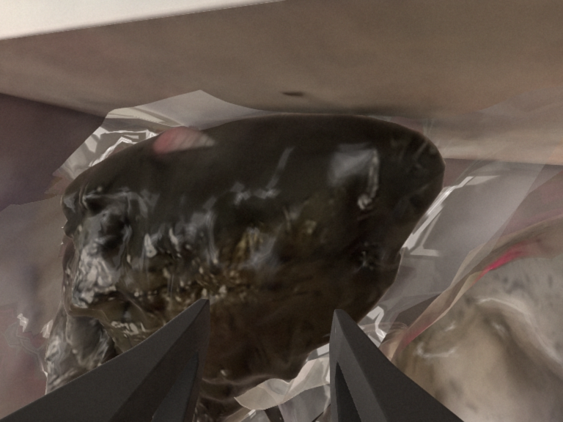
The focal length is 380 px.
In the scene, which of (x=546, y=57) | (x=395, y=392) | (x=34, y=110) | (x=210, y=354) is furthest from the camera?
(x=34, y=110)

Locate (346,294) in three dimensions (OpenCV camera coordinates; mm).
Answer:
(33, 43, 196)

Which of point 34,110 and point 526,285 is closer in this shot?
point 526,285

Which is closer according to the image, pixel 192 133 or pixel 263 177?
pixel 263 177

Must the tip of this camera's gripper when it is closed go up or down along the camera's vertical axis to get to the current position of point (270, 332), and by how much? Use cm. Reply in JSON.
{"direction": "down", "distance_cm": 2.9}

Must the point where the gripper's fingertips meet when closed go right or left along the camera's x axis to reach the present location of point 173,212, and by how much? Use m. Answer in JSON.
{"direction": "left", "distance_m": 0.051}

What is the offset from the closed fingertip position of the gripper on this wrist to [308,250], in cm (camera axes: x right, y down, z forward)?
(1.6, -1.4, 6.5)

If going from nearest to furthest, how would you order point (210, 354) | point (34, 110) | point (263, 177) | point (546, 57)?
point (546, 57) → point (263, 177) → point (210, 354) → point (34, 110)

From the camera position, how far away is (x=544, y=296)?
179 millimetres

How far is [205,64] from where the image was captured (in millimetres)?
133

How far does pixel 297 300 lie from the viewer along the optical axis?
0.189 m

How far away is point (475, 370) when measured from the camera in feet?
0.592

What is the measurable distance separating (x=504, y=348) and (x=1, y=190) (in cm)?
31.4

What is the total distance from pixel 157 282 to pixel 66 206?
79 millimetres

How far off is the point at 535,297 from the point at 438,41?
14.3 centimetres

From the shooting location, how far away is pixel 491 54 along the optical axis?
0.097 m

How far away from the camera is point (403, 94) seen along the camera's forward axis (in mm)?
144

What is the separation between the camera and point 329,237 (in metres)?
0.181

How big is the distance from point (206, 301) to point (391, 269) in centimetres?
10.5

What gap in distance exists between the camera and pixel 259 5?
0.274ft

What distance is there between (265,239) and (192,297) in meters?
0.050

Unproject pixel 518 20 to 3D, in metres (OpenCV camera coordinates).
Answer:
(0.048, -0.039, 0.078)

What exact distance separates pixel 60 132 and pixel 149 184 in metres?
0.131

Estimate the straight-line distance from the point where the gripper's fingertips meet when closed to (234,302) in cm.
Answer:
7.7

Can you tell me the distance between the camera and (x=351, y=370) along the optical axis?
0.275 ft

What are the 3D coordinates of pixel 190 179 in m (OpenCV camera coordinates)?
(-0.047, -0.016, 0.198)

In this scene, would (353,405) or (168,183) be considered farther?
(168,183)
